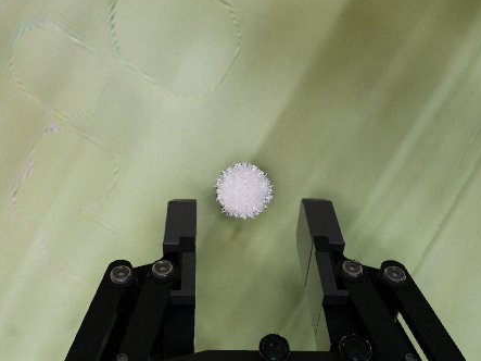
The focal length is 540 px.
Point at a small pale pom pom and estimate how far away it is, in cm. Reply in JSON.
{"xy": [236, 197], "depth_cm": 17.0}
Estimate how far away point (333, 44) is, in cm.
17.8
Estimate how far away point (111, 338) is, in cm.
13.3
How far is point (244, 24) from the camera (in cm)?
17.7
